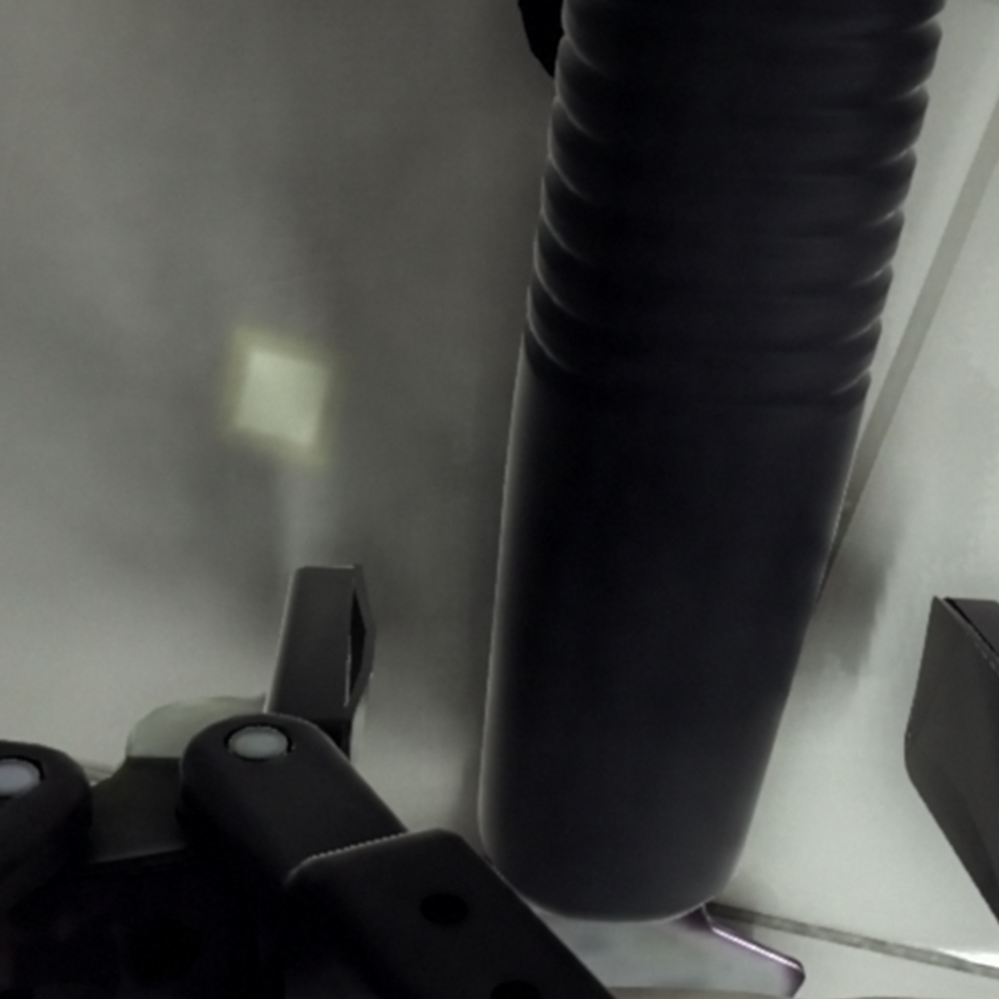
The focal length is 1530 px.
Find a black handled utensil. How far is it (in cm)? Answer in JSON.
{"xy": [681, 45], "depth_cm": 10.7}
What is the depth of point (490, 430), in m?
0.168
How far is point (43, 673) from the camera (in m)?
0.176
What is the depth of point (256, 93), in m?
0.154
